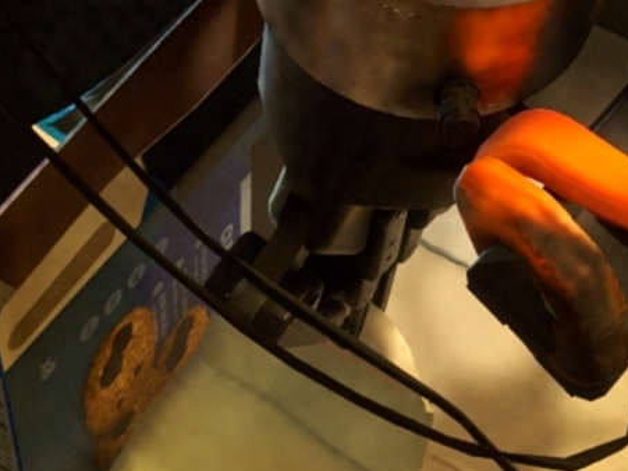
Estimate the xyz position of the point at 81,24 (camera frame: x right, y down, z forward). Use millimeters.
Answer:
(-97, -88, 904)

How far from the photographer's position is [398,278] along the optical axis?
0.812 meters

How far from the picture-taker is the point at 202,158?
0.687m

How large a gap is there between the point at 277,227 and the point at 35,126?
29.4 cm

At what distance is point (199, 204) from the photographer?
706 millimetres

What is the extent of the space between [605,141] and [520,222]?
0.122 ft

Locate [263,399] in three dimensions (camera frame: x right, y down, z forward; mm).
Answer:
(-17, 55, 730)

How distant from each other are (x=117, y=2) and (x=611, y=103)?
41.8 centimetres

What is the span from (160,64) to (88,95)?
0.148 metres

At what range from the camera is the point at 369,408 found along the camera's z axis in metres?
0.525

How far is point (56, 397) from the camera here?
686mm

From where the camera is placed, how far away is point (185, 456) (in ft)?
2.386

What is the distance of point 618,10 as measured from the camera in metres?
0.909

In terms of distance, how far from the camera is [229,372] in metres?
0.730

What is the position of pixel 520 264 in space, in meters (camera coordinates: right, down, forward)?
(0.047, 0.007, 0.497)

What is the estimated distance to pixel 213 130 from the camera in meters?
0.684
